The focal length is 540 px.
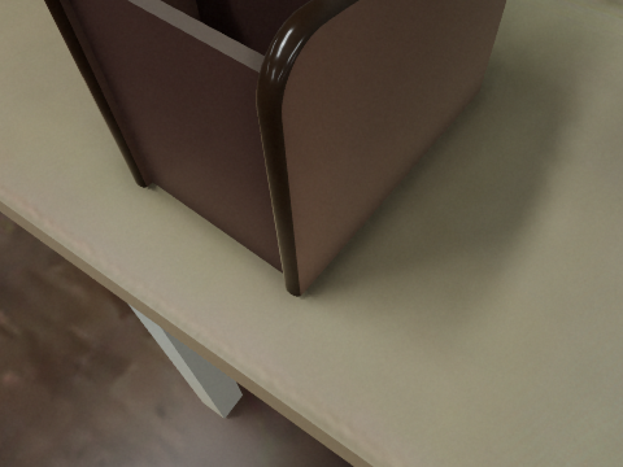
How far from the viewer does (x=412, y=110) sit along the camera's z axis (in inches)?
8.55

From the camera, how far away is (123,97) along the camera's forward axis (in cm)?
20.9

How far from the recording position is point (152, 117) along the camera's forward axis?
205 mm

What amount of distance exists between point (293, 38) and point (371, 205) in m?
0.121

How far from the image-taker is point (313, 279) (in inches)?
9.03

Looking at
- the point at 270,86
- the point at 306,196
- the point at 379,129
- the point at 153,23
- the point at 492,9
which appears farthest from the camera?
the point at 492,9

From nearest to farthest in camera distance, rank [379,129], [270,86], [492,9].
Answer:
[270,86] → [379,129] → [492,9]

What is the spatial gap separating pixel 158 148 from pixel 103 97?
0.028 m

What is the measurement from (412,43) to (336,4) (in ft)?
0.181

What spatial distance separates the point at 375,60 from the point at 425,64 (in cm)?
4.4

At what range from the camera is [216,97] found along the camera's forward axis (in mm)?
161

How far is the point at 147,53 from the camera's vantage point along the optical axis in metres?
0.170

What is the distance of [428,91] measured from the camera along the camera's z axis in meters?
0.221

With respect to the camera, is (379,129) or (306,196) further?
(379,129)

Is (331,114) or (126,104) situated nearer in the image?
(331,114)

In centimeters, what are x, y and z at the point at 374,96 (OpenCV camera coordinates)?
(2.1, -4.6, 18.0)

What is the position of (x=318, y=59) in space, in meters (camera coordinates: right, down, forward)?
(0.002, -0.045, 0.139)

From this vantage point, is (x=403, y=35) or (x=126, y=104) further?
(x=126, y=104)

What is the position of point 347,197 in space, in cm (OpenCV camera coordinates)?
(1.4, -1.4, 21.0)

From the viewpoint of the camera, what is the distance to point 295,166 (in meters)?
0.160

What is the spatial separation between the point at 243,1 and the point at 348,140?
7.2 centimetres

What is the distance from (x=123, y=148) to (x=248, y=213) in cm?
7.0

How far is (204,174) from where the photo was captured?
0.693ft
